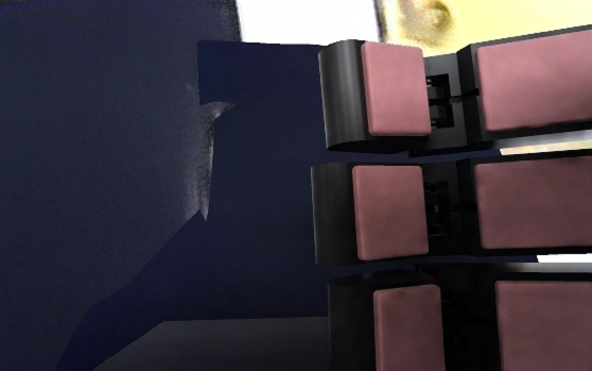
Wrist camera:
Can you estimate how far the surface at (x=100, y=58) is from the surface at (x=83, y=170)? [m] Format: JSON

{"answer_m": 0.100}

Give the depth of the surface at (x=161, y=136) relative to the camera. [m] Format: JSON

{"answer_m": 0.219}

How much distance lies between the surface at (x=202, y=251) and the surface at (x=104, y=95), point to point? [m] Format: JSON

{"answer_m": 0.142}

